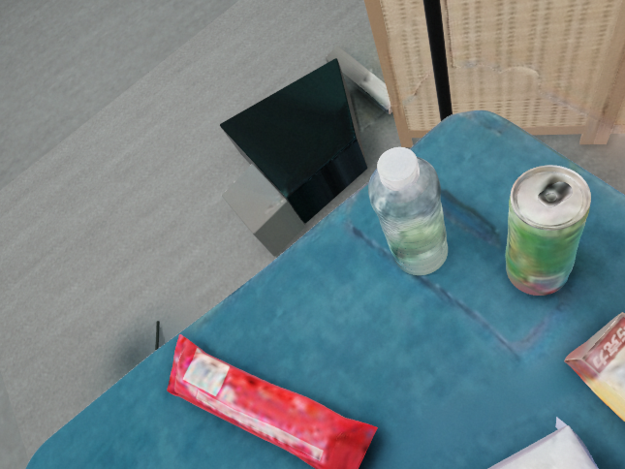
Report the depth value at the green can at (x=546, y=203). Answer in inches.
14.8 inches
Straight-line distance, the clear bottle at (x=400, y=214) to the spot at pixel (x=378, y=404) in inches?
7.8 inches
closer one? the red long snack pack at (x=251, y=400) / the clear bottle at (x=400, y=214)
The clear bottle
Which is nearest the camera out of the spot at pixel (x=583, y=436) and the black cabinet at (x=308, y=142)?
The spot at pixel (x=583, y=436)
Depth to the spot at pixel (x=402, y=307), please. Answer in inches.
20.6 inches
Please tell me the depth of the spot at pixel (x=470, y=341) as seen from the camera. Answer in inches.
19.3 inches
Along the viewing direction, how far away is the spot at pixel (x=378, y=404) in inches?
19.3 inches
